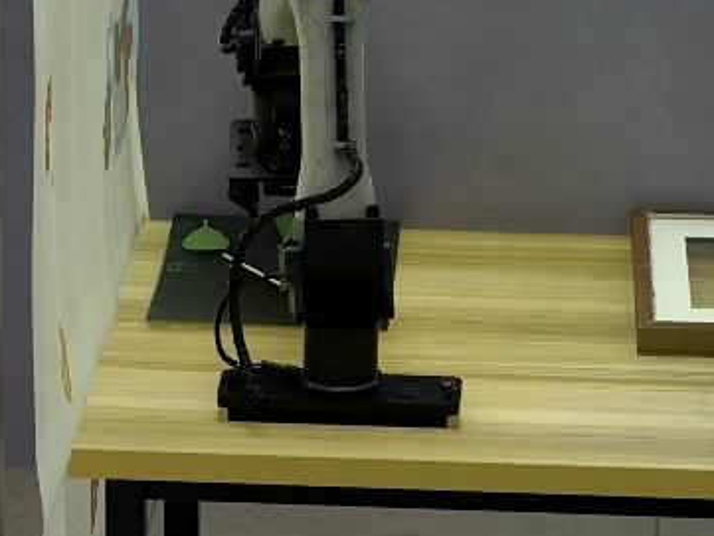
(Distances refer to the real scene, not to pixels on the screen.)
**Question:** I'm wondering how far pixel (x=331, y=357) is from pixel (x=653, y=214). Tell me briefly.
**Answer:** Around 0.57 meters.

**Question:** Along the viewing direction, how far away is pixel (x=681, y=242)? Answer in a sentence.
**Answer:** Its depth is about 4.46 meters.

**Question:** Report the depth value at pixel (x=317, y=501). Tell me briefly.
**Answer:** Maybe 4.04 meters.

